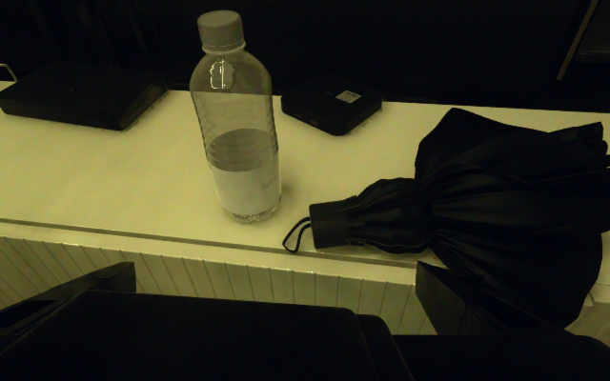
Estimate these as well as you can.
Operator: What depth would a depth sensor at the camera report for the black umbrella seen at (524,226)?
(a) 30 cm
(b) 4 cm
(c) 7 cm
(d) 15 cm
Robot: a
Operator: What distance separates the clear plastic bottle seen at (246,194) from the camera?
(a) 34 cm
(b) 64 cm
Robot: a
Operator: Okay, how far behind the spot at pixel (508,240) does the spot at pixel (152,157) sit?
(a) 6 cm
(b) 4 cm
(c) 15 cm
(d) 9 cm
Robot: c
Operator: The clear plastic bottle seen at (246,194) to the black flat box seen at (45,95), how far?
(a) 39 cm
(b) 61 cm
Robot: a
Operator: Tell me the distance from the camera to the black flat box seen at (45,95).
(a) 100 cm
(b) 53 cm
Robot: b
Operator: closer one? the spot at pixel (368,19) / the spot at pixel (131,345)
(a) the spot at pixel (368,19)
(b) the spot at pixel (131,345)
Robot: b
